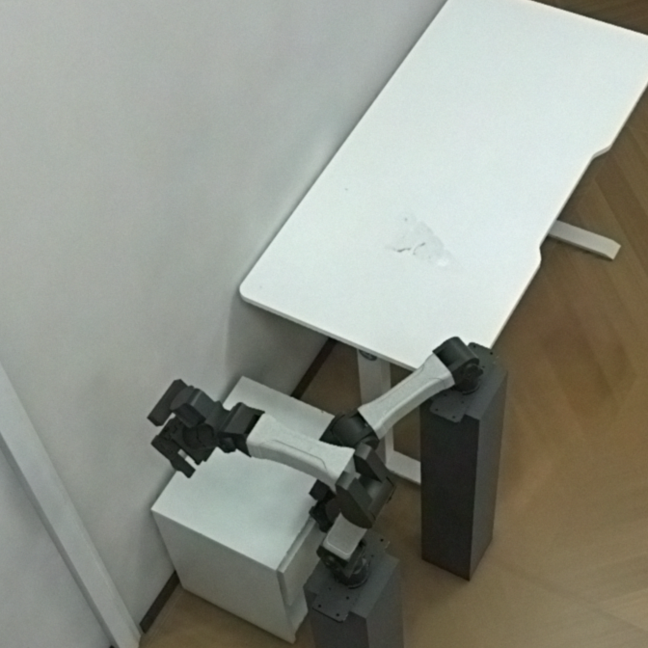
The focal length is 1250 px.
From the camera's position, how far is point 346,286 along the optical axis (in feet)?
9.638

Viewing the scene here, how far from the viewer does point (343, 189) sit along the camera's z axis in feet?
10.221

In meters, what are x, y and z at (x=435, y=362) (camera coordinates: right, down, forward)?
(0.226, 0.078, 2.551)

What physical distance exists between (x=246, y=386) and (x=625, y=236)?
1423 mm

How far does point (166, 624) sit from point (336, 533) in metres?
1.173

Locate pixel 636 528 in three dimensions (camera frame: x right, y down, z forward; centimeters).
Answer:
(83.3, 54.5, 332.0)

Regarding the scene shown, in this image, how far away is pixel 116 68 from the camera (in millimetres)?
2218

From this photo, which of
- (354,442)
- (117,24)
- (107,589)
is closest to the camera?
(117,24)

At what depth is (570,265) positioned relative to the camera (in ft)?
12.641

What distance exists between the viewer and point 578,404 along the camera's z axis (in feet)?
11.682

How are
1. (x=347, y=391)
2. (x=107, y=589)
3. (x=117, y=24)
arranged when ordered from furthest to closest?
(x=347, y=391), (x=107, y=589), (x=117, y=24)

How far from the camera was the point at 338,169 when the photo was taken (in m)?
3.156

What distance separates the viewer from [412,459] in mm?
3459

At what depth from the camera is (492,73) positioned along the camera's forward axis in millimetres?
3311

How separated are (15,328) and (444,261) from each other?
1121 mm

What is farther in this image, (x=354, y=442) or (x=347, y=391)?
(x=347, y=391)

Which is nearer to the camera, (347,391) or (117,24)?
(117,24)

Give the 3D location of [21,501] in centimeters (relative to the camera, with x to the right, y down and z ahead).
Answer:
(-60.6, 35.6, 248.4)

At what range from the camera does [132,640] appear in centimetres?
316.7

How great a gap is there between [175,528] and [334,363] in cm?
91.7

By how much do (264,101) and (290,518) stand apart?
3.094ft

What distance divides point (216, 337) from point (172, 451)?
746mm
